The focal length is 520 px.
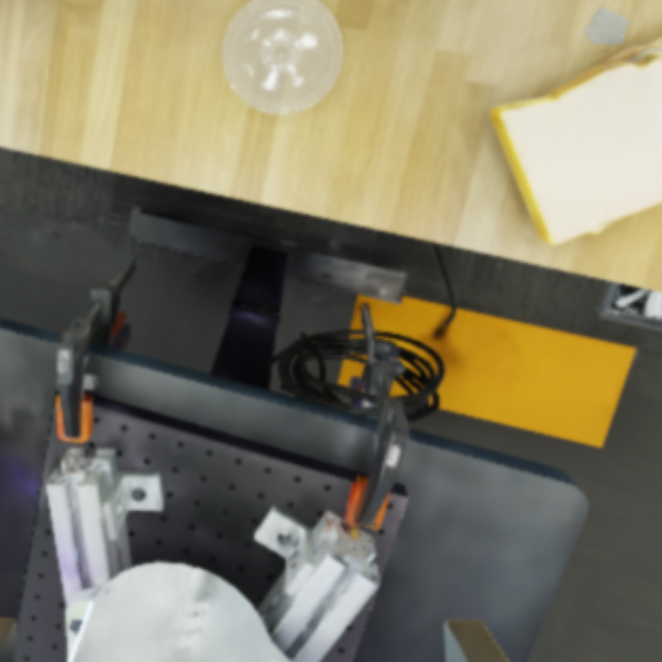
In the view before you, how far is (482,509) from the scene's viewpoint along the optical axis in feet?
1.689

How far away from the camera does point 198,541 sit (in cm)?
50.6

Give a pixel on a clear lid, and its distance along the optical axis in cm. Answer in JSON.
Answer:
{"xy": [276, 66], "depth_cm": 34.4}

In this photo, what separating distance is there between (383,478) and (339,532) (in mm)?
74

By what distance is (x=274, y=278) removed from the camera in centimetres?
95.8

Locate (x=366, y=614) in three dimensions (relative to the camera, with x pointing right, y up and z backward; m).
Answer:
(0.013, -0.222, -0.542)

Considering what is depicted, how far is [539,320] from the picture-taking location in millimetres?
1313

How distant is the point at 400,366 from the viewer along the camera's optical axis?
556 mm

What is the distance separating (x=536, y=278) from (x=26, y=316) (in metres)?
1.220

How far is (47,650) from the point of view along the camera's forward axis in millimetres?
557

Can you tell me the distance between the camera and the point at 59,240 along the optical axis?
1.143m

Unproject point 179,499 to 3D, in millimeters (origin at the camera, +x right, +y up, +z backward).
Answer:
(-142, -134, -487)

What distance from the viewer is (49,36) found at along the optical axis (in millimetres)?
342

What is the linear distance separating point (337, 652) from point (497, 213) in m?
0.408
